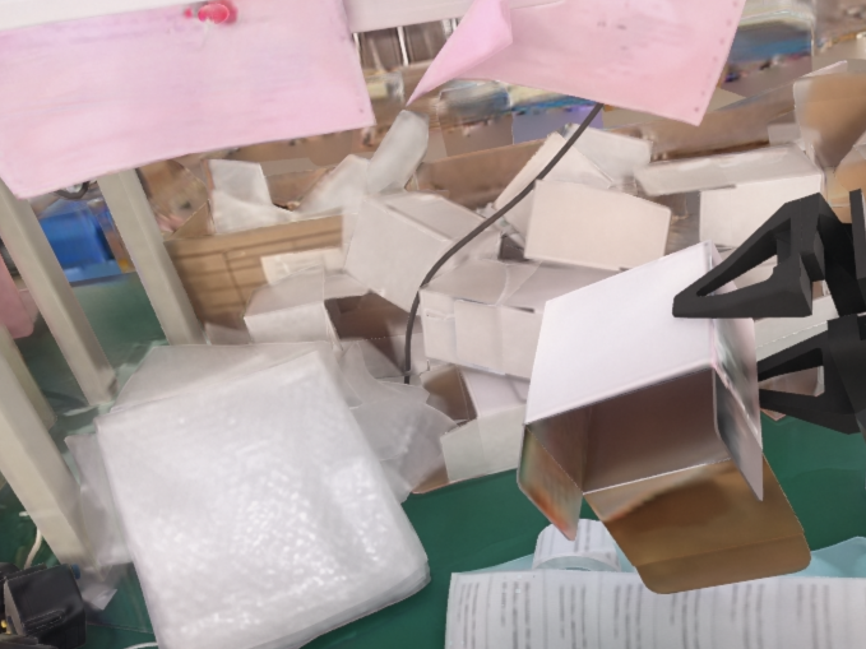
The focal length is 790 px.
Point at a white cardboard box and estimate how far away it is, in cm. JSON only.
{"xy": [671, 421], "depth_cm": 46.9}
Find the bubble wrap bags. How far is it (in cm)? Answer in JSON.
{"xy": [250, 472], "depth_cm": 70.4}
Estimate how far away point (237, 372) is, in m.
0.80
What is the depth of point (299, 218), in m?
1.01
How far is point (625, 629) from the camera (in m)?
0.56
